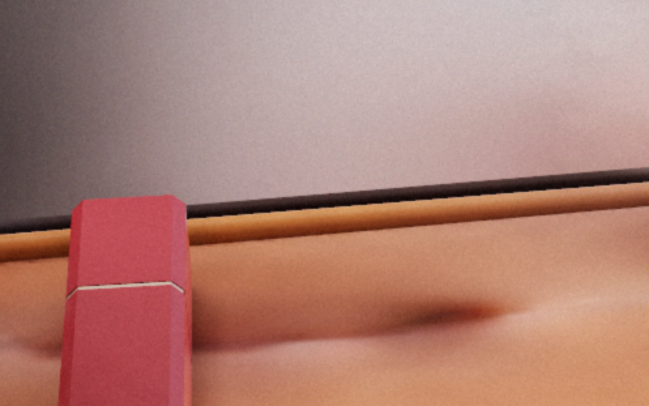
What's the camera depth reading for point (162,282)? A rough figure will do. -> Approximately 18 inches
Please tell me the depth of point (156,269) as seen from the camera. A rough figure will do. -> Approximately 18 inches
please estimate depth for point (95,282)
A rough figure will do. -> Approximately 18 inches
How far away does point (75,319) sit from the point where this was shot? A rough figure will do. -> Approximately 17 inches
